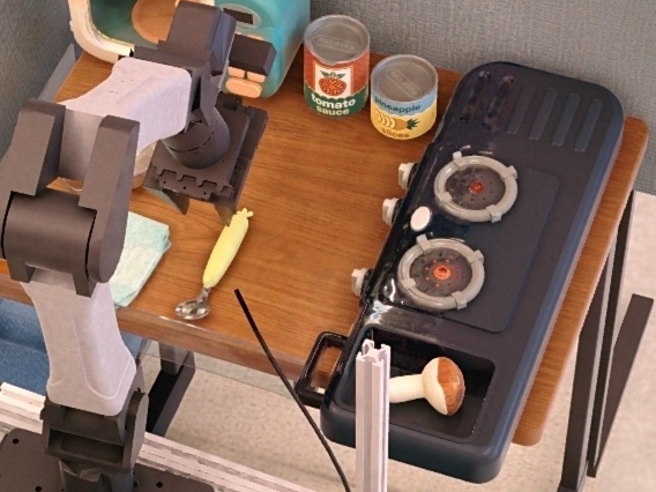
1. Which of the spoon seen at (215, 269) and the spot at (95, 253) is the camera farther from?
The spoon seen at (215, 269).
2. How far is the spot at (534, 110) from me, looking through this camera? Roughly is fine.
~8 feet.
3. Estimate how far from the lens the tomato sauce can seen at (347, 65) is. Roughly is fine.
~8 feet.
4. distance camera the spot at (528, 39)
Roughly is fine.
~8 feet.
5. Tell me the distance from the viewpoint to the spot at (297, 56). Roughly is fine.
~8 feet.
